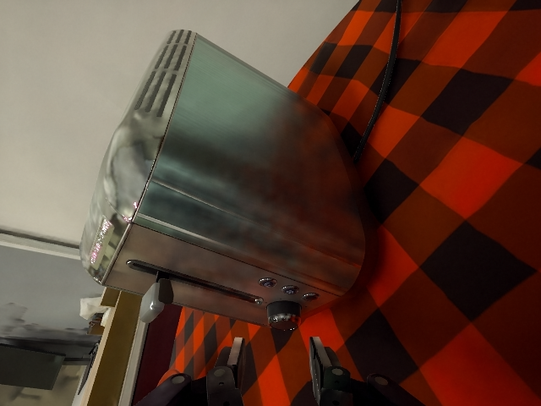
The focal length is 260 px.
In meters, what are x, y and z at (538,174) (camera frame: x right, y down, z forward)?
(0.140, -0.015, 0.134)

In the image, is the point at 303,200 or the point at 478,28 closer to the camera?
the point at 303,200

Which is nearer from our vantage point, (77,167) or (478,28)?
(478,28)

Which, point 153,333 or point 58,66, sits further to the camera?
point 153,333

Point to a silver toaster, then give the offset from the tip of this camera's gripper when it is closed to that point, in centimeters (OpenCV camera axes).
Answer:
(276, 179), offset (0.0, -11.1, -1.1)

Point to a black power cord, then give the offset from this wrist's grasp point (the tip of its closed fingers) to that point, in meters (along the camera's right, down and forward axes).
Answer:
(392, 59), offset (0.110, -0.231, 0.071)

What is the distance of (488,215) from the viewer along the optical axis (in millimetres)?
146

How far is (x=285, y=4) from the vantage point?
1.366ft

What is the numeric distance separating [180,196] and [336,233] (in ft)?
0.327

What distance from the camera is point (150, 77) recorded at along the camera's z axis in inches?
6.06

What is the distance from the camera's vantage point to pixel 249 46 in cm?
46.0

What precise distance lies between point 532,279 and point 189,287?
0.190 metres

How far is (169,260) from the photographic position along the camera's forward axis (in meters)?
0.151

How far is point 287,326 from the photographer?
19.4 cm

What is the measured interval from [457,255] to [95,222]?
20.9 cm

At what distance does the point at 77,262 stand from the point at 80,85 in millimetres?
690

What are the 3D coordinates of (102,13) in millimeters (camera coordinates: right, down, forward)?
(-267, -301, 408)

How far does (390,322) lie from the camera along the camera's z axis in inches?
6.74

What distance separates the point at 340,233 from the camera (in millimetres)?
170
